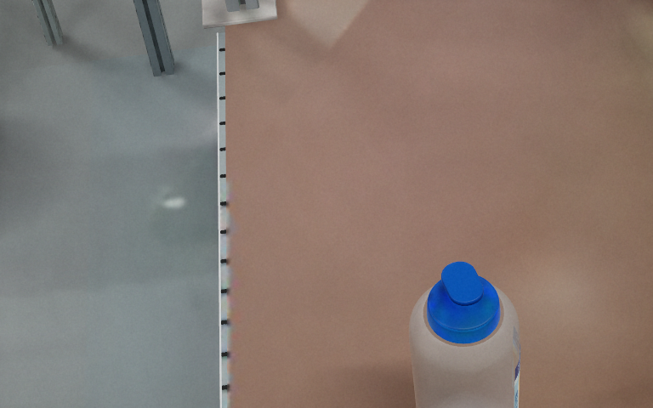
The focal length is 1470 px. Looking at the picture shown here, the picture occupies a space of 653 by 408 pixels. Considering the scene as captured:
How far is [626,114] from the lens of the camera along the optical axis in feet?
5.431

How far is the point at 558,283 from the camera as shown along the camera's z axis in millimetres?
1524

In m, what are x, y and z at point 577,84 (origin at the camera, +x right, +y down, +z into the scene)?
(0.288, -0.137, 1.689)

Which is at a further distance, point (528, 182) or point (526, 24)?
point (526, 24)

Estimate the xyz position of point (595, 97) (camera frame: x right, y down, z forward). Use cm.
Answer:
(30.6, -12.1, 167.5)

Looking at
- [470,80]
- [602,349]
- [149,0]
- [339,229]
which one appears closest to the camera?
[602,349]

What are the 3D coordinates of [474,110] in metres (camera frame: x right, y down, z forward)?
(0.168, -0.106, 1.679)

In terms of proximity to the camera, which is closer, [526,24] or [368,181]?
[368,181]

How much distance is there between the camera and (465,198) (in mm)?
1603

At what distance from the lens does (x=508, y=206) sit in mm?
1592

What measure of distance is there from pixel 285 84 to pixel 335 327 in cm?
34.8

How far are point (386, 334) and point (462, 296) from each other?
0.959 ft

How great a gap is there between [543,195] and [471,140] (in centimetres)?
11.1

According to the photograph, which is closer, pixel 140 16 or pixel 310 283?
pixel 310 283

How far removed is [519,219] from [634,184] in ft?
0.435

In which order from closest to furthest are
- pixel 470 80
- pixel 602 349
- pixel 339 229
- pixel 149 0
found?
pixel 602 349
pixel 339 229
pixel 470 80
pixel 149 0

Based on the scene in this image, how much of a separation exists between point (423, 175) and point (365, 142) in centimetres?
8.2

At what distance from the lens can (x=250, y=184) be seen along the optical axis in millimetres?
1643

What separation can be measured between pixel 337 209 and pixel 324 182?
42mm

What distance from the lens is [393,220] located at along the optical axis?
1594 mm

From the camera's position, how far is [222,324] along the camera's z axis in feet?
5.027

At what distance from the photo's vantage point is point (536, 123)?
1.659m

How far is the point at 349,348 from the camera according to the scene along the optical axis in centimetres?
149.9
